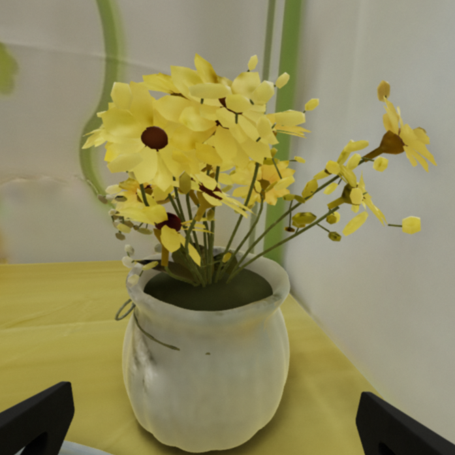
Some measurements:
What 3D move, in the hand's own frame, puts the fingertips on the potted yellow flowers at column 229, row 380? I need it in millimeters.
right: 4; down: 10; forward: 21

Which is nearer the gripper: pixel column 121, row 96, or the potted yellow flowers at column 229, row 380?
potted yellow flowers

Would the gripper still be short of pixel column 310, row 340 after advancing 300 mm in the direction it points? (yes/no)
no

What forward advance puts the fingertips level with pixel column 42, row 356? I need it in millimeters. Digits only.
91

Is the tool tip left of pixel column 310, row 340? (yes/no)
yes

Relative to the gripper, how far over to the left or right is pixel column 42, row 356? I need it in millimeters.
left: 126

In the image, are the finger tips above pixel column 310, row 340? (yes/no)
no

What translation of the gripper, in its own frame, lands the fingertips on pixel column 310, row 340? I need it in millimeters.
right: 69; down: 58; forward: 121

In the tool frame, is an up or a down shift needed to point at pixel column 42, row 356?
down

